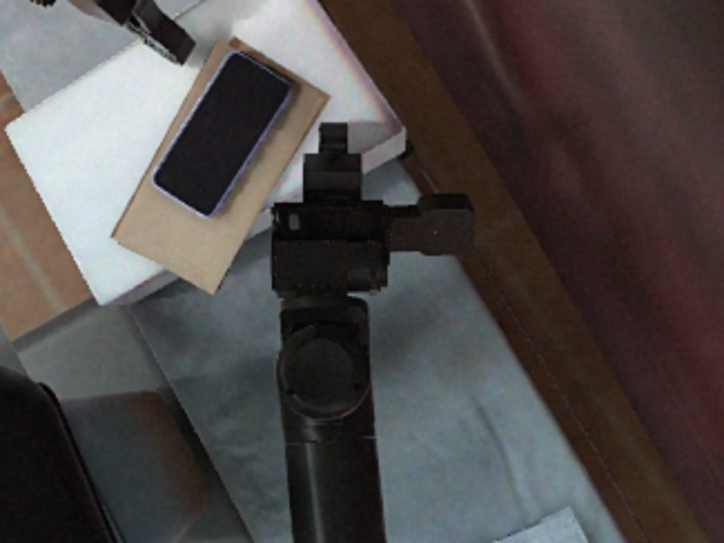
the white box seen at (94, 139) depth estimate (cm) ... 115.8
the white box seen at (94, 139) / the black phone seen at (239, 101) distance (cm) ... 16.2
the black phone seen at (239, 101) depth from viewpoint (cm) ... 113.1
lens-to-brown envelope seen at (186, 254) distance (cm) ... 114.6
